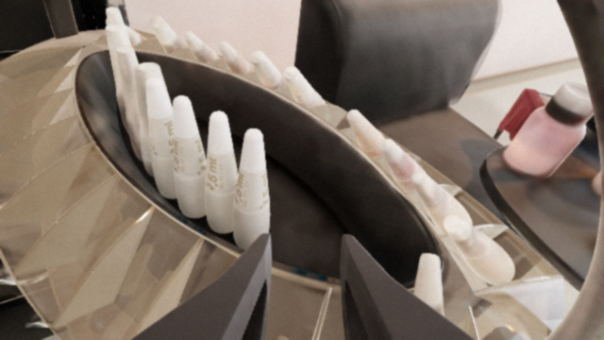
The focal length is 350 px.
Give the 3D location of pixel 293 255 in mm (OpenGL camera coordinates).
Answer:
(-5, -55, -225)

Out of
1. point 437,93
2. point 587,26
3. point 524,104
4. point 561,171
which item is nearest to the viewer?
point 587,26

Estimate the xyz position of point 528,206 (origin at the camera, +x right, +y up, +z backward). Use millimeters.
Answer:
(271, -44, -418)

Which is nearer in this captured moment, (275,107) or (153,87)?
(153,87)

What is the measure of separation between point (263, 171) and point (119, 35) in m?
0.14

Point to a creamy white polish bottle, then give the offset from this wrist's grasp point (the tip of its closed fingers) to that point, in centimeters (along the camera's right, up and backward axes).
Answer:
(160, 28), offset (-12.1, 14.6, -17.8)

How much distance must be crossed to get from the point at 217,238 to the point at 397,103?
710mm

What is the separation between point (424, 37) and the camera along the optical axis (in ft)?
2.33

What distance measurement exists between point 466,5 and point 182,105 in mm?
768

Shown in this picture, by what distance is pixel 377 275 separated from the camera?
0.08 meters

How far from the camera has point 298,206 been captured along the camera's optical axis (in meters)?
0.26

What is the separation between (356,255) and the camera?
9.4 centimetres

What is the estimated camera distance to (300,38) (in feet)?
2.43

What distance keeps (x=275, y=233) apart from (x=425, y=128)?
71.5 centimetres

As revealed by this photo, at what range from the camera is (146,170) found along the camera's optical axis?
252 mm

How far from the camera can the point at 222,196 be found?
203mm

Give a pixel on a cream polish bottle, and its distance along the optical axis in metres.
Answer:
(474, 242), 0.182 metres

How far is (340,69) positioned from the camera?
0.65m

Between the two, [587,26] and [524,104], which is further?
[524,104]
